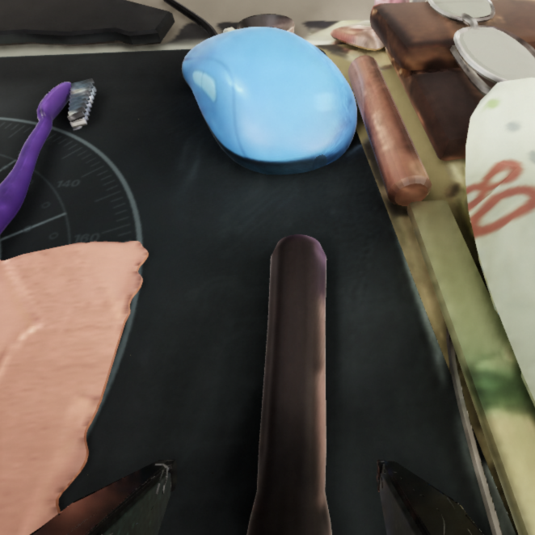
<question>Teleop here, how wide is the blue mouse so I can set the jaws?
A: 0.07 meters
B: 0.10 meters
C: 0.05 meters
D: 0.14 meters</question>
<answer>A</answer>
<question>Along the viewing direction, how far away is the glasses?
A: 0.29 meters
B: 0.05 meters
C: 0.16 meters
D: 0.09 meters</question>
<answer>C</answer>
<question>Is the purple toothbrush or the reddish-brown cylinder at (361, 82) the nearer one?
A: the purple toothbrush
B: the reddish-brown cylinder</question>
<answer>A</answer>
